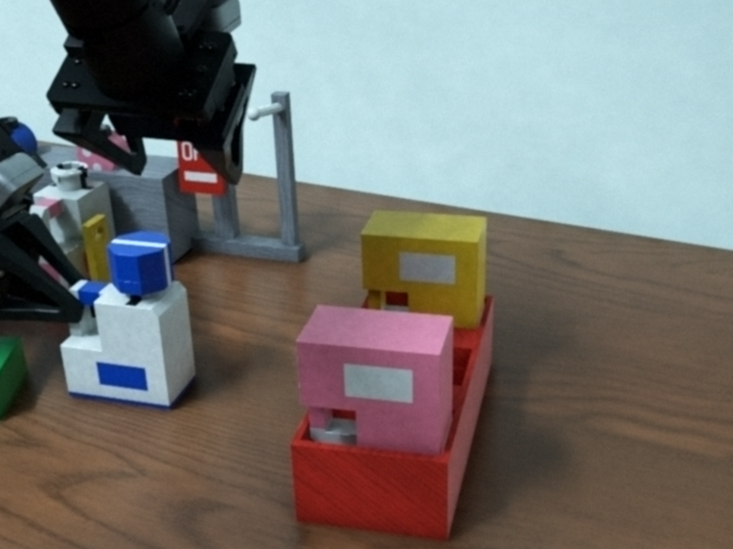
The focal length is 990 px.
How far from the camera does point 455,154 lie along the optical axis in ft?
3.50

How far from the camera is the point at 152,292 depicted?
0.71 m

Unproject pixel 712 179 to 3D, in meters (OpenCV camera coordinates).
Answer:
(0.332, -0.092, 0.949)

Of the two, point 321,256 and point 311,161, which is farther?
point 311,161

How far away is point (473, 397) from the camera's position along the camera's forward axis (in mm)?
681

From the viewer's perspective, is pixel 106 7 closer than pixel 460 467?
Yes

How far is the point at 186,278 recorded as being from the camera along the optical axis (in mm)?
944

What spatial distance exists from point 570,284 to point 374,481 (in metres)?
0.38

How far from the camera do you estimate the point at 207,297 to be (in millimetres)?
906

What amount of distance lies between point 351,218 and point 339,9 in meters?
0.22

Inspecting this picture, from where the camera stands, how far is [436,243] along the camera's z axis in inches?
27.38

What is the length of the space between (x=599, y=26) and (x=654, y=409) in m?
0.40

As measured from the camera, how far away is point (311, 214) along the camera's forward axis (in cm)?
107.7

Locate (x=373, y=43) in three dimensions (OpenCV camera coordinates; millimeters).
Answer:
(8, -245, 1057)

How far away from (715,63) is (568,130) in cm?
15.5

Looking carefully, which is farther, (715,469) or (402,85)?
(402,85)

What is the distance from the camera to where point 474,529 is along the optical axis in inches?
23.98
